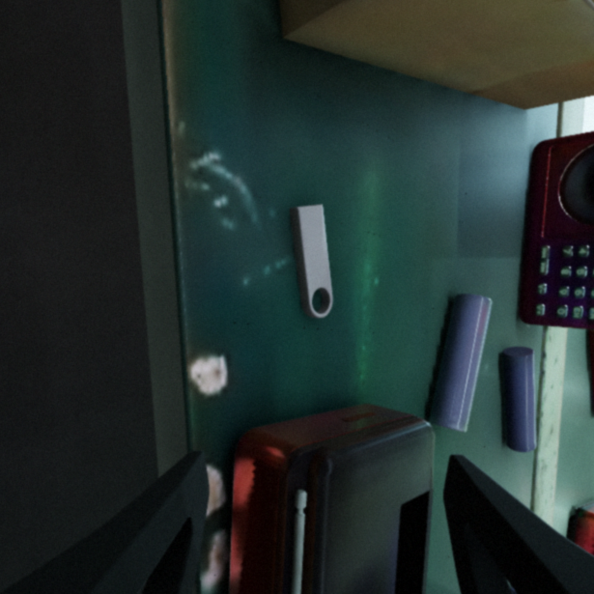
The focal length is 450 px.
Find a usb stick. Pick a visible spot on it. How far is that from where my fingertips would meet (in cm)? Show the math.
Where the fingertips would meet: at (325, 472), depth ~ 10.9 cm
Usb stick: at (317, 254), depth ~ 15.4 cm
Ahead = object depth - fingertip depth = 15.4 - 10.9 = 4.5 cm
Right of the fingertips ~ 0.0 cm
Down from the fingertips ~ -5.9 cm
Total distance = sqrt(ahead**2 + right**2 + down**2) = sqrt(4.5**2 + 0.0**2 + (-5.9)**2) = 7.4 cm
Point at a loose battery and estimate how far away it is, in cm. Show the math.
Pixel: (521, 379)
Edge pixels: (518, 346), (520, 451)
Span in pixels = sqrt((520 - 518)**2 + (451 - 346)**2) = 105 px
Actual span ~ 6.7 cm
Depth = focal length * actual span / span in pixels = 450 * 6.7 / 105 = 28.7 cm
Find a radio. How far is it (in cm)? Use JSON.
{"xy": [314, 486], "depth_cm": 12.4}
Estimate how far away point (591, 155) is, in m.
0.260
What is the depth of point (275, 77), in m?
0.141
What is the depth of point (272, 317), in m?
0.148
